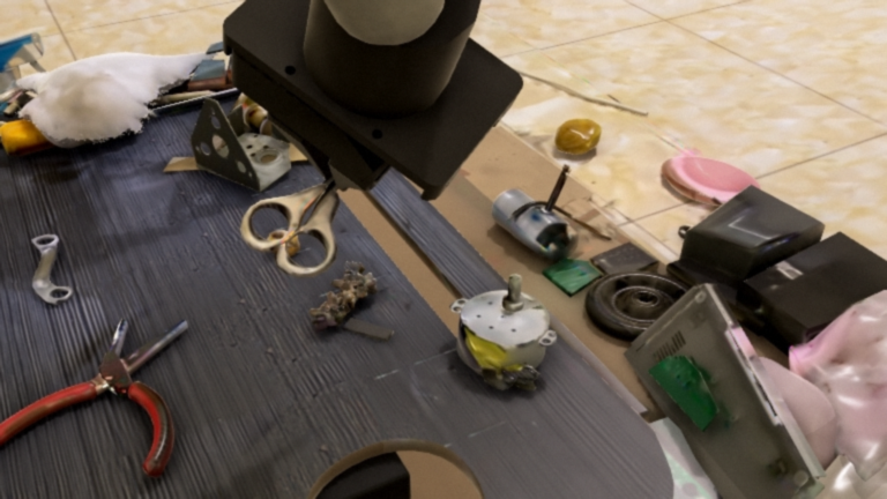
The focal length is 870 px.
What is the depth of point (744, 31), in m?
1.526
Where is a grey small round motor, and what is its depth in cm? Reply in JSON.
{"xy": [515, 322], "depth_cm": 46.8}
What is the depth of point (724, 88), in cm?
134.0
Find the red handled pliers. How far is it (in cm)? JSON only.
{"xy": [109, 373], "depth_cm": 45.9}
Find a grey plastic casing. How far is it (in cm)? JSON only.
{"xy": [753, 449], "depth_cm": 68.8}
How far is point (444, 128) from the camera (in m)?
0.328
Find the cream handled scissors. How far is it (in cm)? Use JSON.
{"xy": [325, 199], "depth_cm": 41.3}
